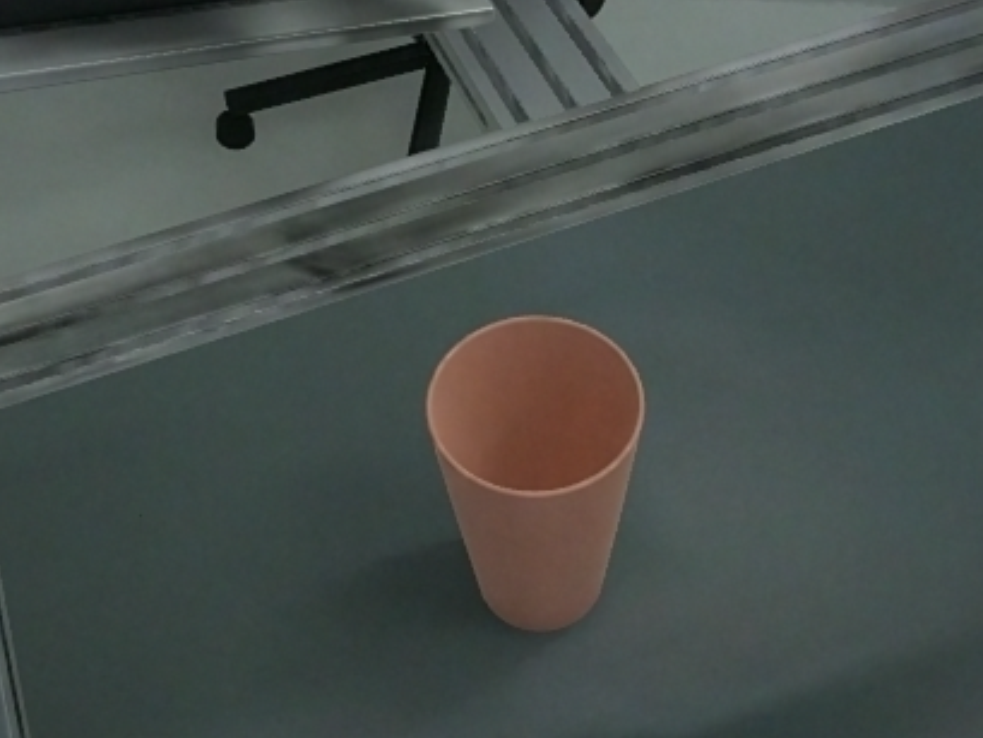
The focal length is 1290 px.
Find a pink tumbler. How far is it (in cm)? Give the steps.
Location: (556, 457)
Endpoints: (449, 499), (636, 441)
Apparent size = sqrt((636 - 449)^2 + (499 - 441)^2) = 196 px
Physical size ≈ 7.4 cm
Distance = focal length * physical size / apparent size = 1290 * 7.4 / 196 = 48.7 cm
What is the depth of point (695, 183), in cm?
70.5
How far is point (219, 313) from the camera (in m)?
0.664
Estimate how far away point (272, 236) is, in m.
0.693
